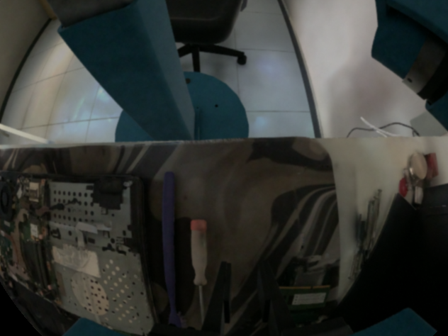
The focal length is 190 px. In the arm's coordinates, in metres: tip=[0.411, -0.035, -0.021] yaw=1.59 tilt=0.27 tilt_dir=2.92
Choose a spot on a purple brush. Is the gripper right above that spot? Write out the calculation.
Purple brush: at (168, 186)
Spot straight below the gripper: (239, 255)
Error right in the image: about -0.071 m
Error up in the image: about 0.068 m
Image right, in the arm's axes = (cos(yaw), sin(yaw)) = (cos(1.59), sin(1.59)) = (-0.019, 1.000)
Image up, in the arm's axes = (-sin(yaw), cos(yaw)) = (-1.000, -0.019)
Move = error right * image right + error up * image up = -0.071 * (-0.019, 1.000) + 0.068 * (-1.000, -0.019) = (-0.067, -0.072) m
Goal = tip + move = (0.411, -0.035) + (-0.067, -0.072) = (0.344, -0.107) m
Distance to move = sqrt((-0.067)^2 + (-0.072)^2) = 0.098 m
Lined up (within 0.02 m)? 0.098 >= 0.02, so no
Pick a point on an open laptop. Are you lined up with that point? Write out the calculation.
Open laptop: at (52, 233)
Spot straight below the gripper: (239, 255)
Error right in the image: about -0.233 m
Error up in the image: about -0.011 m (as if seen from straight overhead; perspective puts the point's pixel above the landing spot)
Image right, in the arm's axes = (cos(yaw), sin(yaw)) = (cos(1.59), sin(1.59)) = (-0.019, 1.000)
Image up, in the arm's axes = (-sin(yaw), cos(yaw)) = (-1.000, -0.019)
Move = error right * image right + error up * image up = -0.233 * (-0.019, 1.000) + (-0.011) * (-1.000, -0.019) = (0.015, -0.233) m
Goal = tip + move = (0.411, -0.035) + (0.015, -0.233) = (0.426, -0.268) m
Distance to move = sqrt(0.015^2 + (-0.233)^2) = 0.233 m
Lined up (within 0.02 m)? 0.233 >= 0.02, so no
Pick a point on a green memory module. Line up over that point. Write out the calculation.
Green memory module: at (295, 293)
Spot straight below the gripper: (239, 255)
Error right in the image: about 0.058 m
Error up in the image: about -0.049 m
Image right, in the arm's axes = (cos(yaw), sin(yaw)) = (cos(1.59), sin(1.59)) = (-0.019, 1.000)
Image up, in the arm's axes = (-sin(yaw), cos(yaw)) = (-1.000, -0.019)
Move = error right * image right + error up * image up = 0.058 * (-0.019, 1.000) + (-0.049) * (-1.000, -0.019) = (0.048, 0.059) m
Goal = tip + move = (0.411, -0.035) + (0.048, 0.059) = (0.459, 0.024) m
Distance to move = sqrt(0.048^2 + 0.059^2) = 0.076 m
Lined up already (within 0.02 m)? 0.076 >= 0.02, so no
